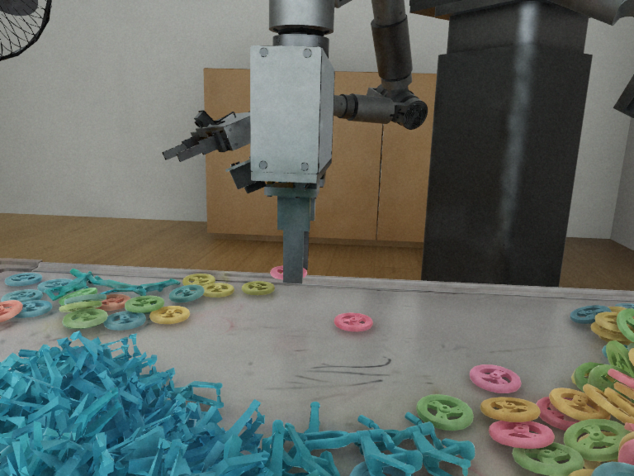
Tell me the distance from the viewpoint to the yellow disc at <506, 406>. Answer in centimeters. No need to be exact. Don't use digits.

twenty-seven centimetres

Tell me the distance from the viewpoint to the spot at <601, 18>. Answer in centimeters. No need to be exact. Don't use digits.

thirty-one centimetres

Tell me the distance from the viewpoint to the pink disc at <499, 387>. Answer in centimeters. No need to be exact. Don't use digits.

thirty centimetres

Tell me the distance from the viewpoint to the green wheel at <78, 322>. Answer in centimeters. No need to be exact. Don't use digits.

thirty-six centimetres

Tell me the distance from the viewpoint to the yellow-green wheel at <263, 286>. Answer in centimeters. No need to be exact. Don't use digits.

forty-six centimetres

